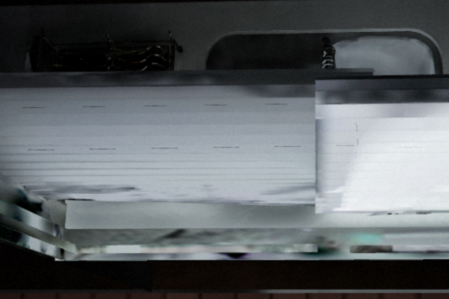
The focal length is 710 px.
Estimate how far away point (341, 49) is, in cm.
213.2
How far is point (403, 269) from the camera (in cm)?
276.1
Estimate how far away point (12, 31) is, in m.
2.128
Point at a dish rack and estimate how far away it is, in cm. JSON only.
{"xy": [69, 61], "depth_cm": 204.8}
